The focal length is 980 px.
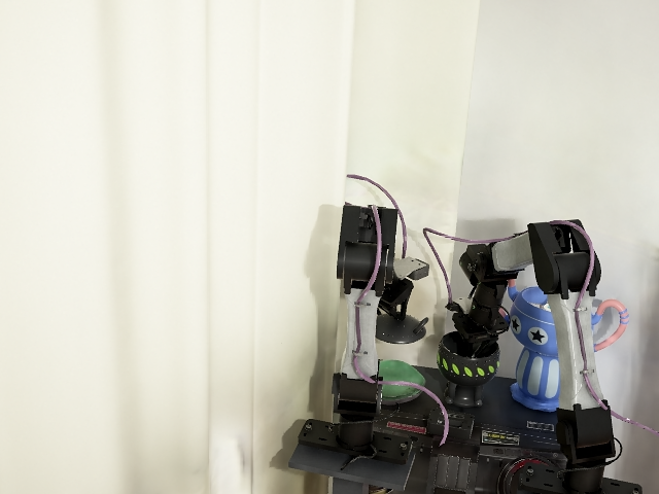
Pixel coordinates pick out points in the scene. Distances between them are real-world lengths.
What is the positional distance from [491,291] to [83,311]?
2.709 feet

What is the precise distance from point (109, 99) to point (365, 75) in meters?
0.715

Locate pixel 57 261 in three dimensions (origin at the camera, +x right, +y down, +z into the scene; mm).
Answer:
(-387, 21, 1398)

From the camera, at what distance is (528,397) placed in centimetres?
207.6

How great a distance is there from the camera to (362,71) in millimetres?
1972

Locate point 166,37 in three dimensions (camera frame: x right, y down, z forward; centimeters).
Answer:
(-23.9, -30.7, 144.4)

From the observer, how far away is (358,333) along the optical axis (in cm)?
164.5

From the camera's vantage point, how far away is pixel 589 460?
5.366 feet

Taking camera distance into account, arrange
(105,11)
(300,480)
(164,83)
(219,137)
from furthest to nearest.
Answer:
(300,480), (219,137), (164,83), (105,11)

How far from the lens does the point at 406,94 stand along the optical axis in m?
2.007

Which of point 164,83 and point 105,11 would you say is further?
point 164,83

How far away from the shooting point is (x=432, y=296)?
7.097 feet

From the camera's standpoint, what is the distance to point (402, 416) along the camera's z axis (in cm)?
202.1

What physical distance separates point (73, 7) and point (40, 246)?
33.5 cm

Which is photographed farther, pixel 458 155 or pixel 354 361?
pixel 458 155

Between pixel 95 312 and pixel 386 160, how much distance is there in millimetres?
816

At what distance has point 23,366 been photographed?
1447 millimetres
